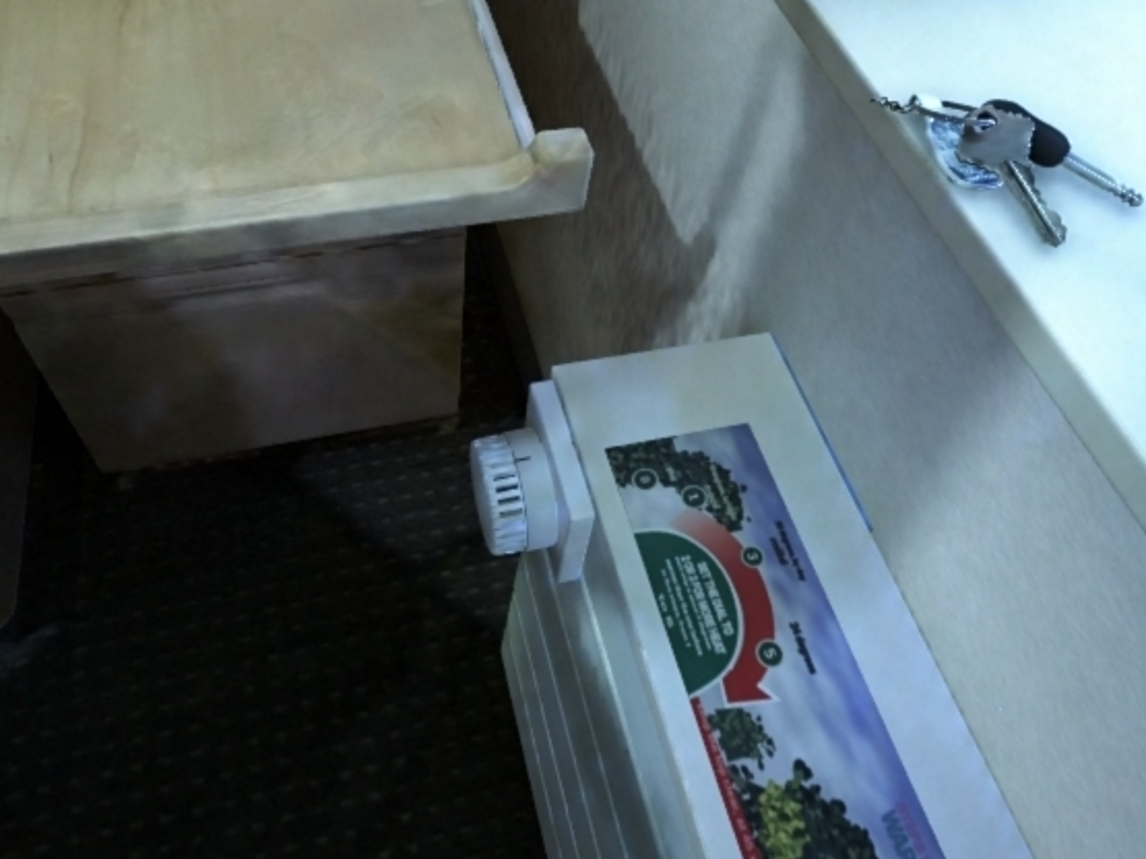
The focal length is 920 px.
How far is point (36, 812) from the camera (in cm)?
84.6
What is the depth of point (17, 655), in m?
0.93
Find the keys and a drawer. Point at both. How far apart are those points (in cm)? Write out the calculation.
Keys: at (957, 149), depth ≈ 32.3 cm
Drawer: at (327, 350), depth ≈ 89.5 cm
Difference in the image plane ≈ 35.3 cm
Depth difference = 89.5 - 32.3 = 57.2 cm
Distance = √(difference in the image plane² + depth difference²) = √(35.3² + 57.2²) = 67.2 cm
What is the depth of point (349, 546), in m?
1.02
